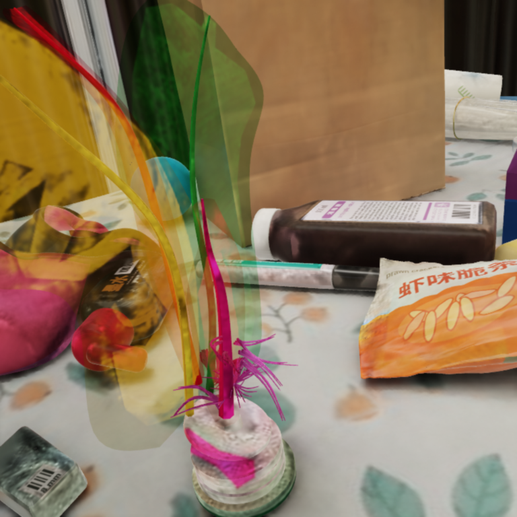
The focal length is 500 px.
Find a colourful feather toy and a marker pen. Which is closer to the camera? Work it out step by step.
Colourful feather toy: pixel (85, 225), depth: about 12.4 cm
Marker pen: pixel (270, 272), depth: about 33.7 cm
Depths: 12.4 < 33.7
Answer: colourful feather toy
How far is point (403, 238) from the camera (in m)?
0.31
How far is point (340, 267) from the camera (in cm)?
32.2
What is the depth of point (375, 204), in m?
0.35
